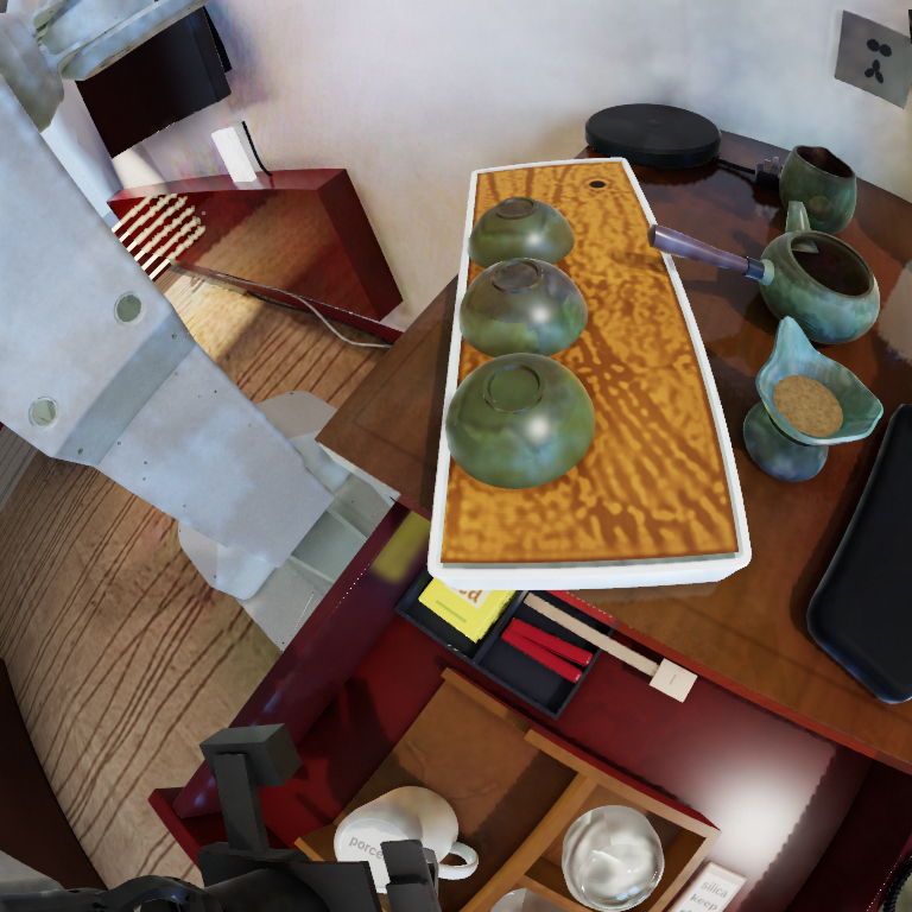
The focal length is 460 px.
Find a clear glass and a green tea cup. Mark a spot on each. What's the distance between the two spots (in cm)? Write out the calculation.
Clear glass: pixel (610, 873), depth ~ 20.1 cm
Green tea cup: pixel (515, 295), depth ~ 24.8 cm
Offset across the image ~ 37.1 cm
Depth offset = 24.8 - 20.1 = 4.7 cm
Total distance = sqrt(offset across the image**2 + depth offset**2) = sqrt(37.1**2 + 4.7**2) = 37.4 cm
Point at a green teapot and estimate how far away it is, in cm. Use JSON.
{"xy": [844, 311], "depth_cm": 20.2}
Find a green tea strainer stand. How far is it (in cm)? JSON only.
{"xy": [790, 426], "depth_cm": 17.1}
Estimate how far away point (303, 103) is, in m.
0.79
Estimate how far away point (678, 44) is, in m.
0.35
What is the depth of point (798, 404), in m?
0.19
